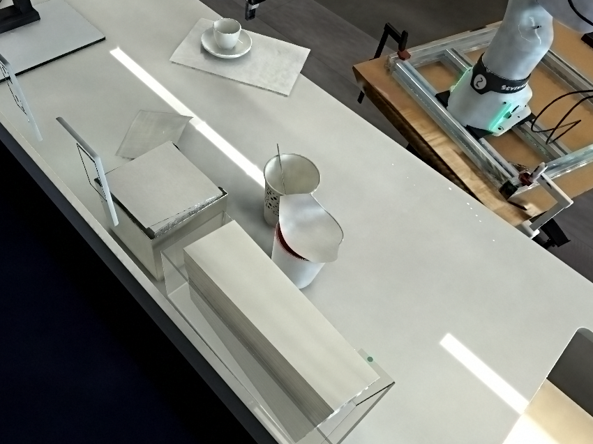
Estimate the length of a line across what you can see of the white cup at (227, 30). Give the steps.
Physical span: about 7.0 cm
Endpoints: (227, 18), (227, 50)
Apparent span = 50 - 18 = 32 px
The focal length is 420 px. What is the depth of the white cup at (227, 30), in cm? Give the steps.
Distance from the camera = focal length * physical span / apparent span = 420 * 7.0 / 32 = 91.9 cm
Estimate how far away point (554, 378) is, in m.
0.802
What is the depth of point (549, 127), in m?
1.148
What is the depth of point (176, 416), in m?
1.372
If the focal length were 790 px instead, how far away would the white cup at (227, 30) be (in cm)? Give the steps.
Distance from the camera = focal length * physical span / apparent span = 790 * 7.0 / 32 = 172.8 cm
